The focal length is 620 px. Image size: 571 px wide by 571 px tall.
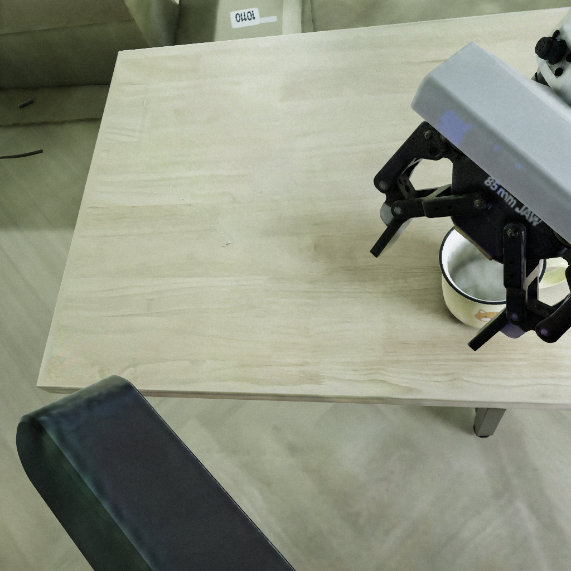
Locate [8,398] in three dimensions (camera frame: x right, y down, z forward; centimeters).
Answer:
(-67.6, 27.6, 151.7)

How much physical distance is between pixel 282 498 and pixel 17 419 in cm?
67.7

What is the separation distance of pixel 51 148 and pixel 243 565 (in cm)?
185.3

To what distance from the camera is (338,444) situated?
1312mm

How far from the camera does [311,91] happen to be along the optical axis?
0.821 meters

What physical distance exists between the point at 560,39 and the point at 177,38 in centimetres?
177.9

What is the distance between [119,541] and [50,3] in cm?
171.6

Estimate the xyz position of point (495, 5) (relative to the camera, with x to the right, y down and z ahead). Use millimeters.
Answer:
(575, -767, 1706)

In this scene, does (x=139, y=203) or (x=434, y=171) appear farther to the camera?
(x=139, y=203)

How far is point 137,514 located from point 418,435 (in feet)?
3.896

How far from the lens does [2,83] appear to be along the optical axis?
6.337 feet

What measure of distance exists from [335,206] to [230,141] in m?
0.177

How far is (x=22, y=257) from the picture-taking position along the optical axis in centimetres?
168.4

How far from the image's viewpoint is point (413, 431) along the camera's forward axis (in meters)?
1.292

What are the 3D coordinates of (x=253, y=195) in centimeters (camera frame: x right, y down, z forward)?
(-4.0, -11.2, 77.2)

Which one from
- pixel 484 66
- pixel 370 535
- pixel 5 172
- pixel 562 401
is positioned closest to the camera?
pixel 484 66

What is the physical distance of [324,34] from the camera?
2.814 ft

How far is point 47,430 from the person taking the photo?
0.585ft

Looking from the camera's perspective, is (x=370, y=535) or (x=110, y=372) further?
(x=370, y=535)

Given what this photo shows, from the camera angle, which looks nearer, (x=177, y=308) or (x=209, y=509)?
(x=209, y=509)

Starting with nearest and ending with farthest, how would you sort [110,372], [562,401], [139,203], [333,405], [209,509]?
[209,509] → [562,401] → [110,372] → [139,203] → [333,405]

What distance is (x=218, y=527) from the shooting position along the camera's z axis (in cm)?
17.3

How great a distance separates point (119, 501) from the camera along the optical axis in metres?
0.170
